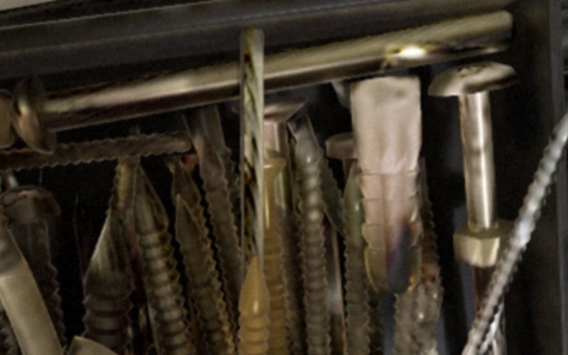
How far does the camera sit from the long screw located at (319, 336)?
9.9 centimetres
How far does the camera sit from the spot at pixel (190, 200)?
9.8 centimetres
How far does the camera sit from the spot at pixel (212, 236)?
11.0 centimetres
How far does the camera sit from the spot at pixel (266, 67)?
9.0 centimetres
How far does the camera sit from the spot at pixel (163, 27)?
8.3 centimetres
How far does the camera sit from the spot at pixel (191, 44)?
9.6 centimetres
